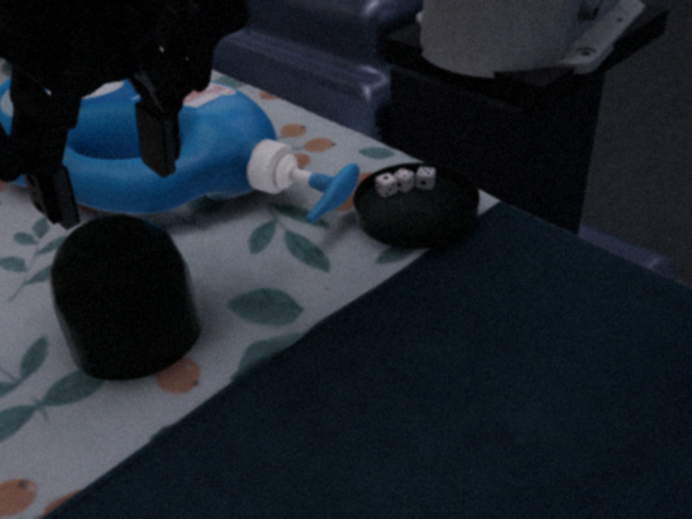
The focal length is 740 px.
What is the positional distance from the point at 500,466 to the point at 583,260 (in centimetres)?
16.6

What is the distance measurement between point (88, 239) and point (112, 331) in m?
0.05

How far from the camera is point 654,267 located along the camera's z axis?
112.3 cm

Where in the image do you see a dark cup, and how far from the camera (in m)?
(121,317), 0.378 m

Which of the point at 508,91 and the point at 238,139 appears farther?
the point at 508,91

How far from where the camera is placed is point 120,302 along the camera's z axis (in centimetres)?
37.5

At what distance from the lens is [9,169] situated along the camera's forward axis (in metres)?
0.31

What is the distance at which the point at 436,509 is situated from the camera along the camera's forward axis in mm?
334

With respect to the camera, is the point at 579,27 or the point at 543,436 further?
the point at 579,27

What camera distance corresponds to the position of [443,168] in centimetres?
52.8

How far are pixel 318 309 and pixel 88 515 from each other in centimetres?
16.7

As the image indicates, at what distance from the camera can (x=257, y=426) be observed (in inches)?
14.77

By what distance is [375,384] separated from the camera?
0.39 m

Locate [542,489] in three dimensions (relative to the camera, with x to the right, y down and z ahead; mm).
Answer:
(88, 104, 339)

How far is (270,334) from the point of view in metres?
0.42

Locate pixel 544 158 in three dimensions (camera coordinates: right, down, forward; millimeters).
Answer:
(180, -91, 681)

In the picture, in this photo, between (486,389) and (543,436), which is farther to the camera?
(486,389)

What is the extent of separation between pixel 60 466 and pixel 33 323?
0.12 metres
